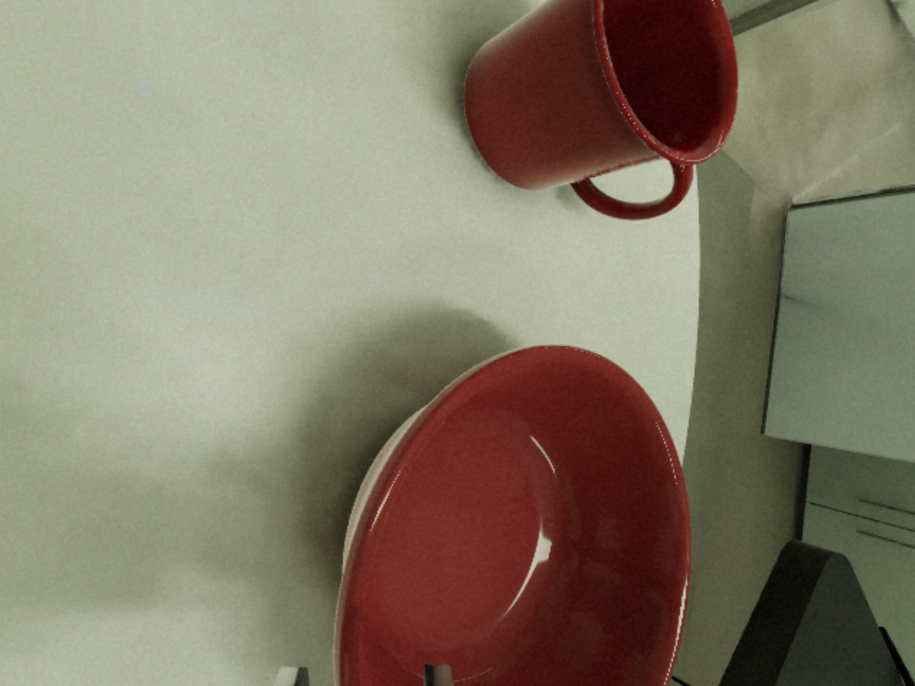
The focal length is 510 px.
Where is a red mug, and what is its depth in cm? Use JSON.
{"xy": [649, 55], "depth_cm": 23.9}
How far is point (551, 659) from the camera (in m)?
0.217
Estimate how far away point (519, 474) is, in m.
0.238
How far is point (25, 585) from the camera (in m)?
0.147
